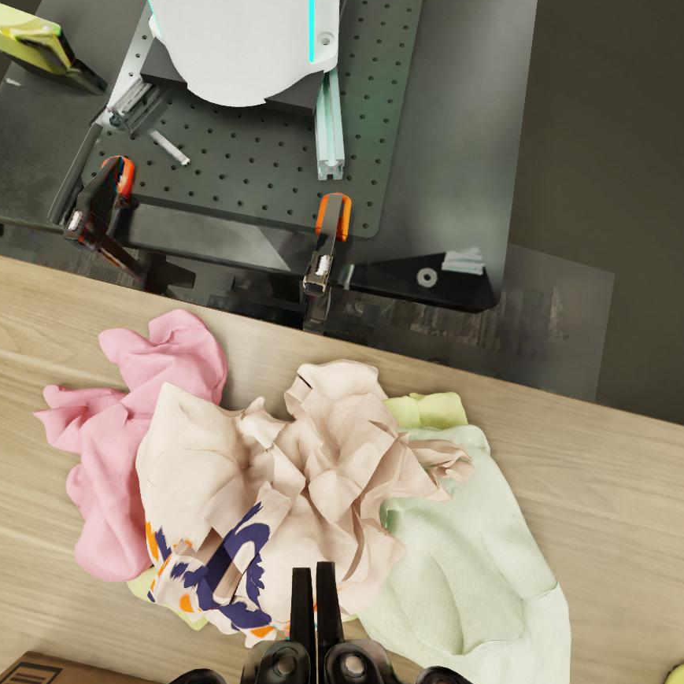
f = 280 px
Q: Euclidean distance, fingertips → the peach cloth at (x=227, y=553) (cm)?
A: 10.3 cm
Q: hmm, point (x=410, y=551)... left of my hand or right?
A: right
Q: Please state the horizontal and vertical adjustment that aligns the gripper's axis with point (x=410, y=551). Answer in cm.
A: right 8.5 cm / down 5.9 cm
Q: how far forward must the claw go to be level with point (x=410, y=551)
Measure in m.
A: 0.132 m
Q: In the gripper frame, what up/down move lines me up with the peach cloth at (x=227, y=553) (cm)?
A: down 3.2 cm
